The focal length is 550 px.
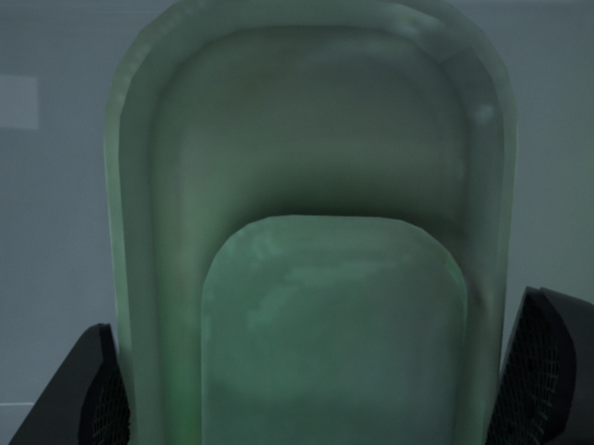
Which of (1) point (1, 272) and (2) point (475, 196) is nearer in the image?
(2) point (475, 196)

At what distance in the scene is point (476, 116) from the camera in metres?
0.112

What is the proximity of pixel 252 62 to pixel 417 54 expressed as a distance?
0.034 meters

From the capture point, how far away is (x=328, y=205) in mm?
122

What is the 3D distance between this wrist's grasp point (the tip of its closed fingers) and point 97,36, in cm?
13.5

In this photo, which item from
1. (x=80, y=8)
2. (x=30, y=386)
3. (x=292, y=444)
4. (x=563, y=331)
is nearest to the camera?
(x=563, y=331)

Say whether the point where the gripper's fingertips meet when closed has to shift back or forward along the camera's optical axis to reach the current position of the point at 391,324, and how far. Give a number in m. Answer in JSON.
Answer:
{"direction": "back", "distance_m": 0.027}

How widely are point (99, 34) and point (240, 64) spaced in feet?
0.352

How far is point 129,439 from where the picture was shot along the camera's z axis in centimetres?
11.8

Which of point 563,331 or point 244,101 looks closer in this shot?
point 563,331

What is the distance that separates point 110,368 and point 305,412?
0.039m

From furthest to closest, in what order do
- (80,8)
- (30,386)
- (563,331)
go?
(30,386) → (80,8) → (563,331)

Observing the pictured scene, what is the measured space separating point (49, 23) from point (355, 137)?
0.453ft

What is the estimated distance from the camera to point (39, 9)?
0.646ft

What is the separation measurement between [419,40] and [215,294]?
6.5 cm

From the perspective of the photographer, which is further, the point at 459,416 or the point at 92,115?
the point at 92,115

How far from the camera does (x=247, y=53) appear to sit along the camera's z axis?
0.114m

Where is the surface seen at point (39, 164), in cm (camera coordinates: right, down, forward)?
(-9.7, -2.2, 20.7)

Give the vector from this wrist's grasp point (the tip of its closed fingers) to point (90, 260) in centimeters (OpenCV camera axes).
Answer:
(-8.4, -0.8, 8.4)

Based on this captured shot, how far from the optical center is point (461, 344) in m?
0.110

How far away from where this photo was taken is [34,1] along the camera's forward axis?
19.9cm

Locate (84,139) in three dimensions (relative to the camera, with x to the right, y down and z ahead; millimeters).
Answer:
(-79, -31, 206)

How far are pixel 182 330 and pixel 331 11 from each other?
77 millimetres

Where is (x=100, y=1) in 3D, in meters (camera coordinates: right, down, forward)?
(-0.071, -0.080, 0.199)

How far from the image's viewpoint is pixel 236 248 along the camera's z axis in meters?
0.107

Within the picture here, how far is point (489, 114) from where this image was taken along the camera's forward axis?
0.355 feet

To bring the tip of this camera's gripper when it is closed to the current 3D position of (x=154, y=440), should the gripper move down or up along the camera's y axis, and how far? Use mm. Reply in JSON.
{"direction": "down", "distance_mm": 26}
